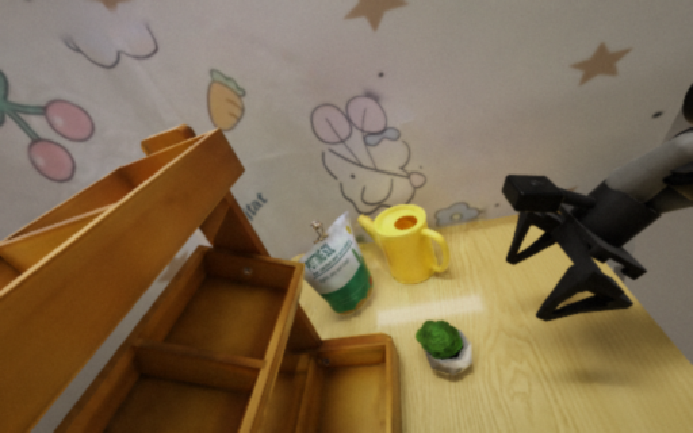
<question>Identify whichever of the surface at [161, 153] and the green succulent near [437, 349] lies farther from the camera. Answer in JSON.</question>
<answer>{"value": "green succulent near [437, 349]"}</answer>
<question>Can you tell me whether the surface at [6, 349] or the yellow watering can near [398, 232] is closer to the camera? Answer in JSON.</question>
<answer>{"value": "surface at [6, 349]"}</answer>
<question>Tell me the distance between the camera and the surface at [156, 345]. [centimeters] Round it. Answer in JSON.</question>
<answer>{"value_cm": 29}</answer>
